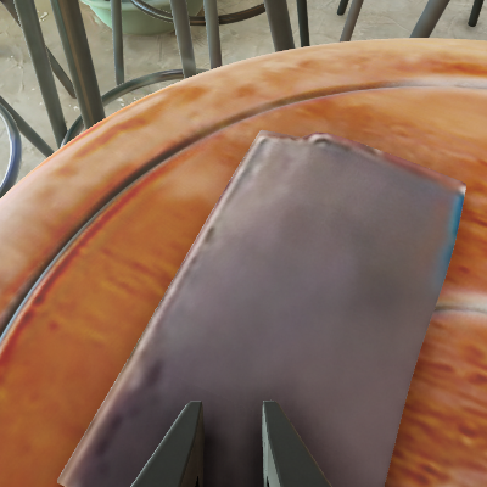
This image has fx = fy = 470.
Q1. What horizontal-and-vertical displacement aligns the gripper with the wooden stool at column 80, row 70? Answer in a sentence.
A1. Shift it 0.146 metres left and 0.044 metres up.

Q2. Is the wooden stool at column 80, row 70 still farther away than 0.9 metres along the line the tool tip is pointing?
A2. no

